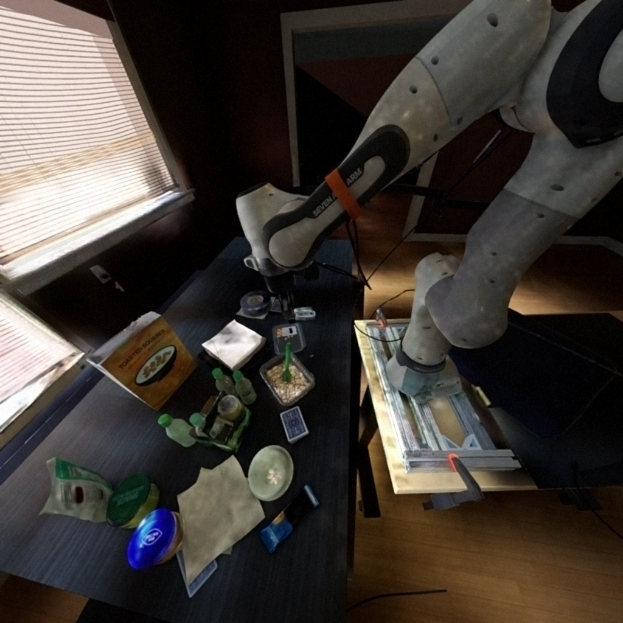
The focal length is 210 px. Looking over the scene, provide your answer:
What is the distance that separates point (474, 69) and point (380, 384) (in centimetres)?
71.0

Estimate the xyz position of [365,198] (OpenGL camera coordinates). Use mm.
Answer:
(76, 159, -296)

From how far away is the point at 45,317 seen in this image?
3.353ft

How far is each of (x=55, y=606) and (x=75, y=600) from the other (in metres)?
0.078

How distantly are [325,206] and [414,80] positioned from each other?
6.72 inches

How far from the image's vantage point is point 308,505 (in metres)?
0.529

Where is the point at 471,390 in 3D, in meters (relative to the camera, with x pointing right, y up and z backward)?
(0.532, -0.262, -0.697)

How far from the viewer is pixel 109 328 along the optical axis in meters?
1.315

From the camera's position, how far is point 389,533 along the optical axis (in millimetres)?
1002

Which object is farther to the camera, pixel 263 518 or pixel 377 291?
pixel 377 291

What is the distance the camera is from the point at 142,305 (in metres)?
1.531

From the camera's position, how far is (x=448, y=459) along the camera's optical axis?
0.525 meters

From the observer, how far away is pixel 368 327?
863mm

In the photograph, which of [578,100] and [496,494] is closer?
[578,100]

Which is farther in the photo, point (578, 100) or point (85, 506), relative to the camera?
point (85, 506)

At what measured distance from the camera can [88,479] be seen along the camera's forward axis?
517mm

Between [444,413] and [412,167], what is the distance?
679mm

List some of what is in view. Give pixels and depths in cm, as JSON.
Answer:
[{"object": "blue lid", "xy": [157, 535], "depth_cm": 46.1}, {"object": "cereal box", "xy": [129, 353], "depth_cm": 60.0}, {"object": "beige napkins", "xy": [219, 494], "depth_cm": 55.4}, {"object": "green cardboard bottle carrier", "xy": [230, 444], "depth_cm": 58.1}]
